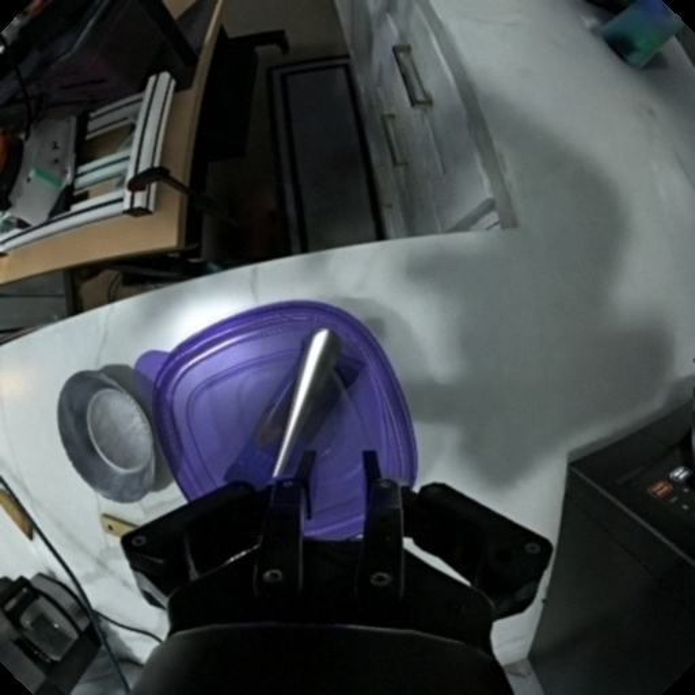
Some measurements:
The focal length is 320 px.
the silver fork located at (312, 356) to pixel (439, 319) dist:
4 in.
the silver fork located at (312, 356) distance from lens:
7 in.
proximity winner pixel (326, 120) vs pixel (578, 592):
Pixel (578, 592).
straight-line distance the round metal dish located at (98, 424) to pixel (326, 120):
51 in.
pixel (532, 338) → pixel (508, 56) length:
12 in.
camera-to-round metal dish located at (98, 424) distance:
10 in.
